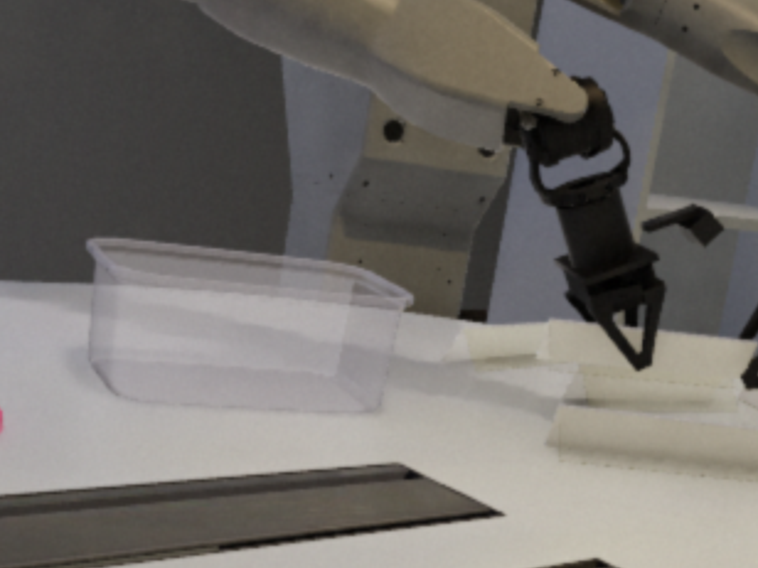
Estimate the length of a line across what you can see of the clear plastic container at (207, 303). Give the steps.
Real span ≈ 23.2 cm
Opposite edges: (91, 316), (393, 348)
Span in pixels = √((393 − 91)² + (348 − 316)²) = 304 px
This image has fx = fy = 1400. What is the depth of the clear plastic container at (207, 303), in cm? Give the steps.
Depth = focal length × real span / span in pixels = 1400 × 23.2 / 304 = 106.8 cm
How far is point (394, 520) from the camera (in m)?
0.882
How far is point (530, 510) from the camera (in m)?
0.958
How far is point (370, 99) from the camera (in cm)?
156.1
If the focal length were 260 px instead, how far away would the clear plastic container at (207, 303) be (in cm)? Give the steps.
Depth = focal length × real span / span in pixels = 260 × 23.2 / 304 = 19.8 cm
